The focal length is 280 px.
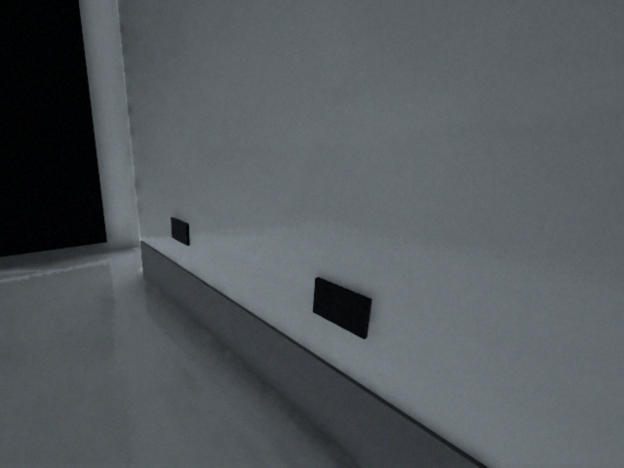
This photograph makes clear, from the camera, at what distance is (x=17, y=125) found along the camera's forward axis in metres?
0.13

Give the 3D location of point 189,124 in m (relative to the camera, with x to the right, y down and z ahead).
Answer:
(-0.038, -0.034, 0.087)

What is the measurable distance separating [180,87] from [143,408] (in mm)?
91

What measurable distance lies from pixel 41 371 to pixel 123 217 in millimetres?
116

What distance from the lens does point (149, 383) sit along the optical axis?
7.5 cm

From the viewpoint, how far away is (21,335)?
90mm

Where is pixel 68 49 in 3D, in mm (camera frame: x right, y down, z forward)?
(-120, -91, 136)

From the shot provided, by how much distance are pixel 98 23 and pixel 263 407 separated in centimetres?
19.9

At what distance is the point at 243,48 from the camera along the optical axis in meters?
0.07

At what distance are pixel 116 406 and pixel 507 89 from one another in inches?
3.92

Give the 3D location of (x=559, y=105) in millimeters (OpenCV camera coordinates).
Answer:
(27, -14, 31)

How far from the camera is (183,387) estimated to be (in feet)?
0.25

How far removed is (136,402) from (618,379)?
0.09 m

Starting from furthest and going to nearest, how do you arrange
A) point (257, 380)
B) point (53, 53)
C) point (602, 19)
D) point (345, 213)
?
point (53, 53) > point (257, 380) > point (345, 213) > point (602, 19)

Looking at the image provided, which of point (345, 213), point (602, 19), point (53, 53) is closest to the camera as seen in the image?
point (602, 19)

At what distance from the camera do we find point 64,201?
0.15 metres

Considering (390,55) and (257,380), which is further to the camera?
(257,380)

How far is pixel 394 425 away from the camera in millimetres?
51

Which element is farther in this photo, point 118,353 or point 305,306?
point 118,353

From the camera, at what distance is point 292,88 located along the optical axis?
0.185ft

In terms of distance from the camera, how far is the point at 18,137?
0.13 meters

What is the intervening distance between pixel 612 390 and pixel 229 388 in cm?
7.6

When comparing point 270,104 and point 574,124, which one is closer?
point 574,124
